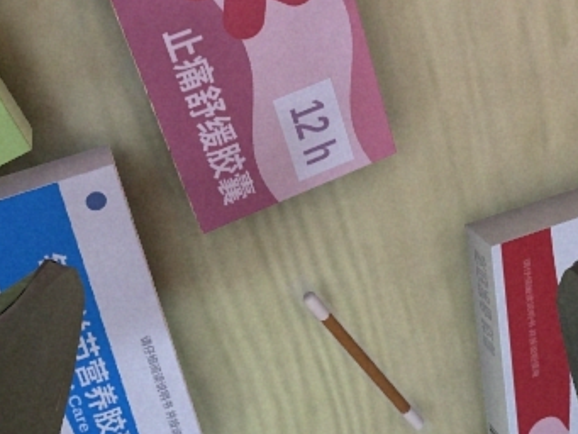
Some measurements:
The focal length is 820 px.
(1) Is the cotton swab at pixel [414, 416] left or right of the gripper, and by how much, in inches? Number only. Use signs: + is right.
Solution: +1.6
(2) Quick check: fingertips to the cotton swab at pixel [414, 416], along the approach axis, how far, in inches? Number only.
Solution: 2.1
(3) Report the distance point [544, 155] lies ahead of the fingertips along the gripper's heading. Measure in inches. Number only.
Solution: 4.8
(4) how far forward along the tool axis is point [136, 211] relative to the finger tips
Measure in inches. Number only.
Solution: 3.2
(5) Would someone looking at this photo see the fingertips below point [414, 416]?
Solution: No
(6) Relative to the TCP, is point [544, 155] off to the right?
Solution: Yes
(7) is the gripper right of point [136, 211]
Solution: Yes
